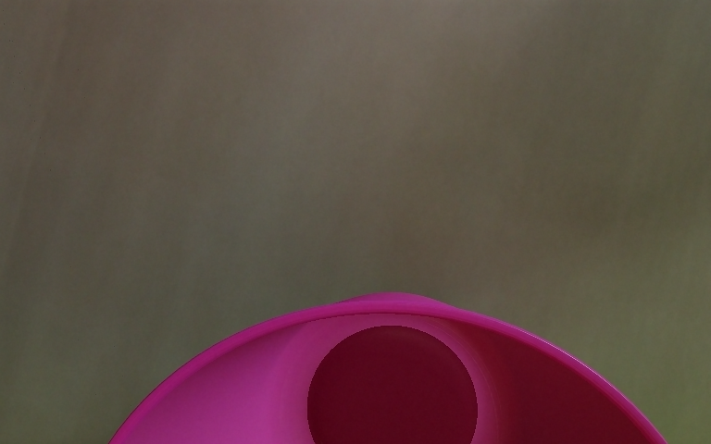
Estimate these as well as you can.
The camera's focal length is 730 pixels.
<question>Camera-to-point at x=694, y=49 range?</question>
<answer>6.3 inches</answer>
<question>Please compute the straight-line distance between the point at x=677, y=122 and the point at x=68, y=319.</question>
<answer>5.7 inches</answer>
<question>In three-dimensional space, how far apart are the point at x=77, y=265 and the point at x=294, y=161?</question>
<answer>2.2 inches</answer>
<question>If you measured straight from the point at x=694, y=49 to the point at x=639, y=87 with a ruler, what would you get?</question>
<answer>0.6 inches</answer>
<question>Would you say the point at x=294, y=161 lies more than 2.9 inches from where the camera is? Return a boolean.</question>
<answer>True</answer>
